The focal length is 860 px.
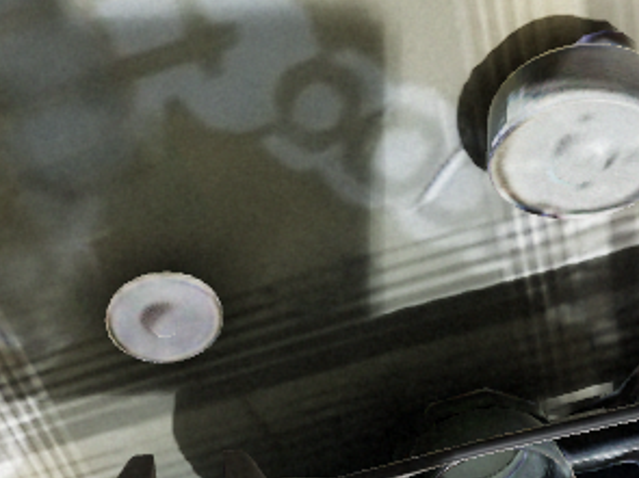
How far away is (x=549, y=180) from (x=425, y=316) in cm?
3.9

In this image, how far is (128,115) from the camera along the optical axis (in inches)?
5.68

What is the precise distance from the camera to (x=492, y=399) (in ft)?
0.581

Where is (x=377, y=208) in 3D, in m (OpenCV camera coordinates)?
(0.010, -0.005, 0.159)

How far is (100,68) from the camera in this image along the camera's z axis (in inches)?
5.51

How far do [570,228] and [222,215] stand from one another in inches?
2.52

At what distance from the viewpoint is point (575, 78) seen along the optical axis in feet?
0.441

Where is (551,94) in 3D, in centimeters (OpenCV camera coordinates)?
(3.3, -2.1, 13.4)

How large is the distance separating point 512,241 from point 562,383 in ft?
0.120

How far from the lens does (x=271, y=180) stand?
15.4 centimetres

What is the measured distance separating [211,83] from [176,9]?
1.3 centimetres

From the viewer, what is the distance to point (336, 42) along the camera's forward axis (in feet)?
0.476

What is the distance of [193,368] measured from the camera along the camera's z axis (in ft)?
0.554

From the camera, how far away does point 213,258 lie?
159 mm
